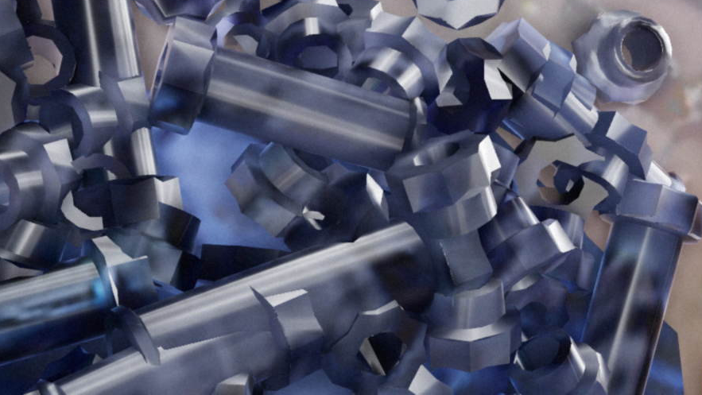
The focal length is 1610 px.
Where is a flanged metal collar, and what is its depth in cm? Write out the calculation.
Location: (602, 70)
Opposite edges: (615, 11), (631, 103)
Apparent size = sqrt((631 - 615)^2 + (103 - 11)^2) = 93 px
True size ≈ 1.8 cm
Depth = focal length * true size / apparent size = 1610 * 1.8 / 93 = 31.2 cm
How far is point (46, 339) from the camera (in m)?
0.261
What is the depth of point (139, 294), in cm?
26.4
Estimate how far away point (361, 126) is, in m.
0.275
